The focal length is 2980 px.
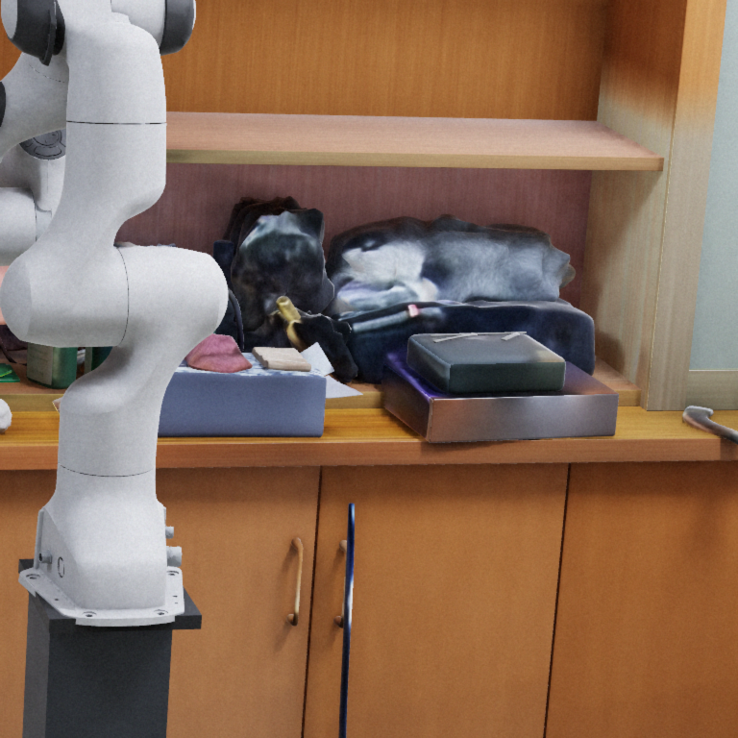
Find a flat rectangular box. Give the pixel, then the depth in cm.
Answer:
[450,413], 406.5 cm

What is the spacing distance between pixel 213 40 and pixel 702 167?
72.7cm

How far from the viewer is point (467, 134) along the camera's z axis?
4.31m

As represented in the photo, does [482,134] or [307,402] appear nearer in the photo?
[307,402]

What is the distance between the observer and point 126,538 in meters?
3.29

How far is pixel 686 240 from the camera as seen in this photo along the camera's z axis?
4256 mm

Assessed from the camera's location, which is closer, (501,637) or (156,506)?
(156,506)

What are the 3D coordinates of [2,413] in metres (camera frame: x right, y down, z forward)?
(-0.486, 0.059, 3.947)

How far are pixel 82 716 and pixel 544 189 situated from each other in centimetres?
144.7

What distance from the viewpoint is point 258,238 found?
420.1 centimetres

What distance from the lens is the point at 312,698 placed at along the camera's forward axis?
4.18m

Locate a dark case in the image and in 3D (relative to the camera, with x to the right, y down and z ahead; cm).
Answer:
[465, 357], at (13.3, -1.5, 408.9)

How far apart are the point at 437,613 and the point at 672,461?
0.40 m

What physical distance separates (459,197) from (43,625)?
1.33m

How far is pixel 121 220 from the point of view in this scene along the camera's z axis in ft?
10.69

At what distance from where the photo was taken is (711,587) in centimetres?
430.8

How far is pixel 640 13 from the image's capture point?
4.33m

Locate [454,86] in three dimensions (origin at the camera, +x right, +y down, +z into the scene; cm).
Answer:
(12.6, -41.9, 442.4)
